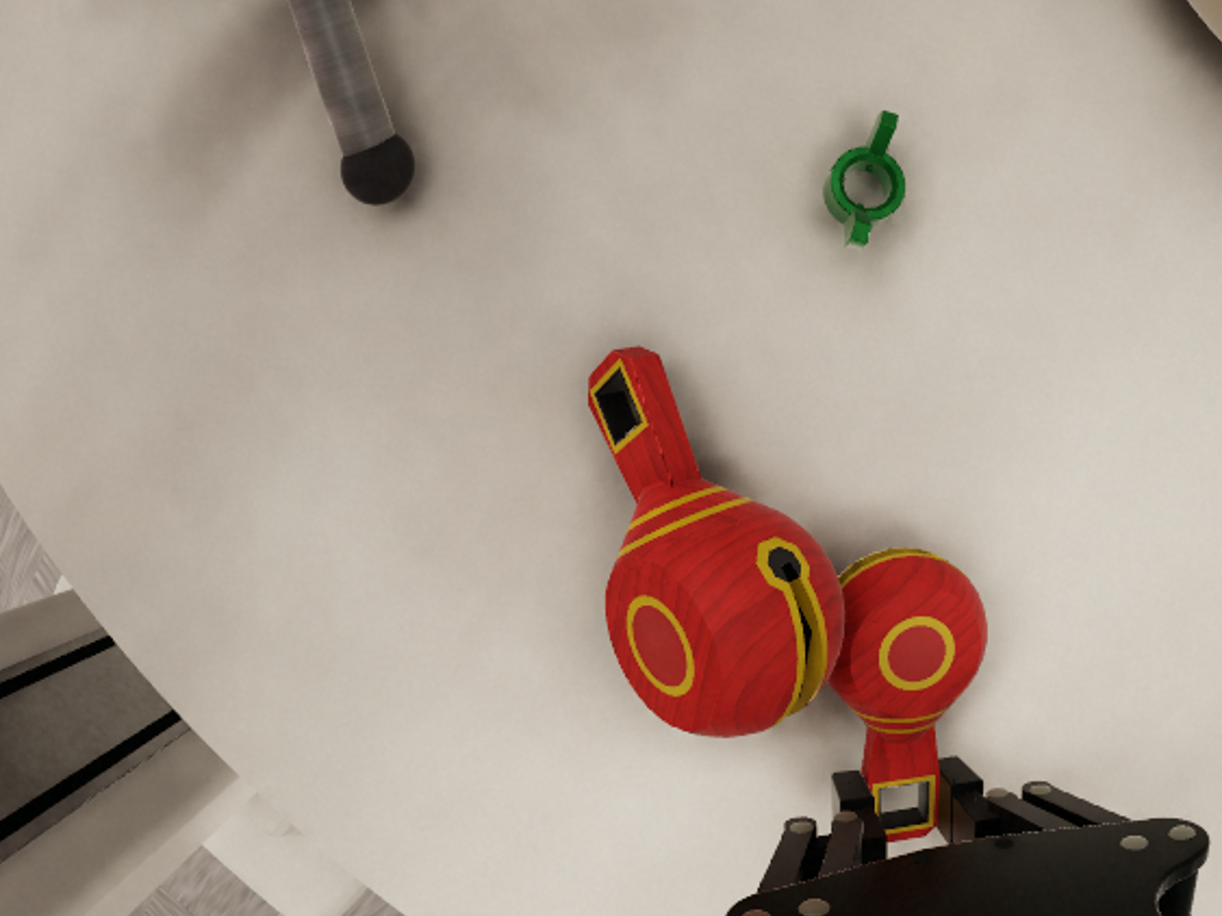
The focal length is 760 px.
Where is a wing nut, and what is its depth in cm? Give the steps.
Pixel: (843, 209)
Edges: (842, 155), (900, 204)
Span in pixels = sqrt((900 - 842)^2 + (204 - 155)^2) = 76 px
True span ≈ 1.8 cm
Depth = focal length * true span / span in pixels = 760 * 1.8 / 76 = 18.0 cm
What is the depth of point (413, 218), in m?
0.176
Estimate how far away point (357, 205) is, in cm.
17.5
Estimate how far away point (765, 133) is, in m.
0.178
